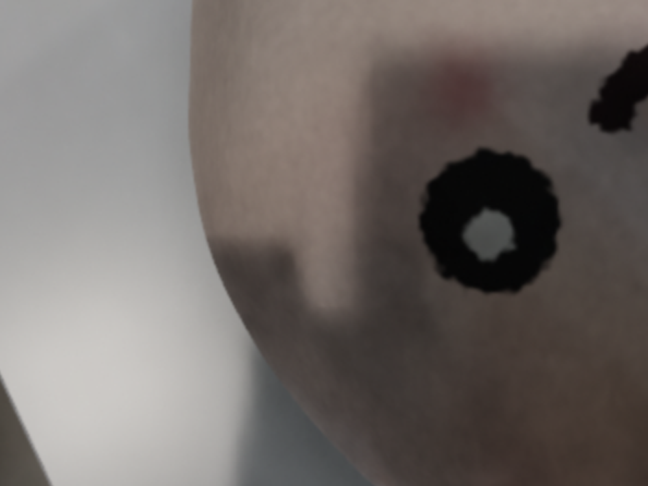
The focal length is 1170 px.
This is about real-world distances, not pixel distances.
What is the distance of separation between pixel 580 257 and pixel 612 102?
12 millimetres

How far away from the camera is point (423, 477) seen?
0.339ft

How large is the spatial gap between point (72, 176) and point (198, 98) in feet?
0.176

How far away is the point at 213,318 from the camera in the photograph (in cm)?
16.0

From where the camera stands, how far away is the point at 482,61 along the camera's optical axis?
0.091 metres

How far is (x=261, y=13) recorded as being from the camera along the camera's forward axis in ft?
0.332

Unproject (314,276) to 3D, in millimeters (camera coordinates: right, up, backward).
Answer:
(-1, -3, -100)

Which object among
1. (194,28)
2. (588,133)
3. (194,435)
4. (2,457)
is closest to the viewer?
(588,133)

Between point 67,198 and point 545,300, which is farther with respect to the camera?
point 67,198

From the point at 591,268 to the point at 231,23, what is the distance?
0.040 meters

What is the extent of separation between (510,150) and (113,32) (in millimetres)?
87

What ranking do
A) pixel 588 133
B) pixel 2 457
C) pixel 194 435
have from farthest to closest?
pixel 2 457 → pixel 194 435 → pixel 588 133

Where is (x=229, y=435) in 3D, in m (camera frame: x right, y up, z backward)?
(-0.012, -0.026, -0.159)

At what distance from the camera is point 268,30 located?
0.328 ft

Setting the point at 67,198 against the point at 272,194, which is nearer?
the point at 272,194

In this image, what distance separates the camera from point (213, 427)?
159 millimetres

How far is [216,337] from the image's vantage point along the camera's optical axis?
160 millimetres

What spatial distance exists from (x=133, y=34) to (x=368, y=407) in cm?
7.9

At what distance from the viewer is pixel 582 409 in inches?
3.63

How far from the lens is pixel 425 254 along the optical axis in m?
0.094

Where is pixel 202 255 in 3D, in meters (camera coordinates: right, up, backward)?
(-0.016, -0.002, -0.160)
